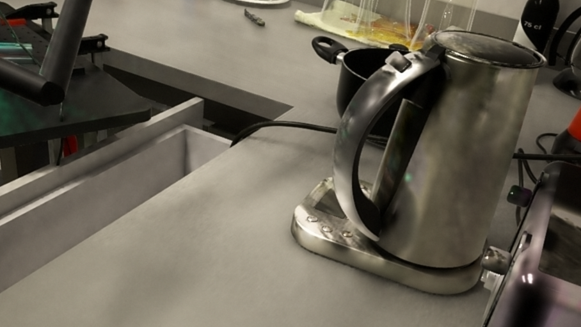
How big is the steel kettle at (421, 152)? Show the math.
True size: about 24.5 cm
Edge pixels: (387, 254), (464, 30)
Size in pixels = sqrt((464 - 387)^2 + (254 - 30)^2) = 237 px
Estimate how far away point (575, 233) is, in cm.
43.4
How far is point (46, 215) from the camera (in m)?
0.816
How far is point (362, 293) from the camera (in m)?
0.627
